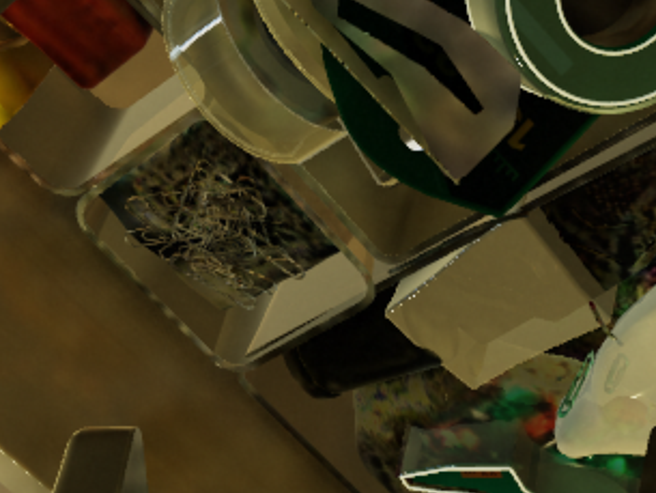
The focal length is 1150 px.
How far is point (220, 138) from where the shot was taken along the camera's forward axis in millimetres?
355

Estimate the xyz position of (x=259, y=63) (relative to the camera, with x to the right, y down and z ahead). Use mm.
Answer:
(-18, -48, 303)

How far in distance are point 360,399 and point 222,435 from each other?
0.055 m

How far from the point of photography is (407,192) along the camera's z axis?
14.79 inches

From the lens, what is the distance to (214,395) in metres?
0.388

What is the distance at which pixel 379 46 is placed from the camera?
11.14 inches

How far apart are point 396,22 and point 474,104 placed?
0.098 ft

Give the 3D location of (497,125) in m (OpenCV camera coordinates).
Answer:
(0.043, -0.030, 0.289)

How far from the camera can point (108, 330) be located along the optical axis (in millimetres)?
363

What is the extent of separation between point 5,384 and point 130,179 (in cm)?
8.2

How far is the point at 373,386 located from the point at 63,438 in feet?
0.372

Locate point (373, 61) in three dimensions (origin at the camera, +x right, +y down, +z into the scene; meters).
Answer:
(0.011, -0.046, 0.291)

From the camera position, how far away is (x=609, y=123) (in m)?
0.320

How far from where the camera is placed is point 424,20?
276mm

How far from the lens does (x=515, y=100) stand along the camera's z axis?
28.4cm

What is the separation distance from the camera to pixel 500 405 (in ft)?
1.247
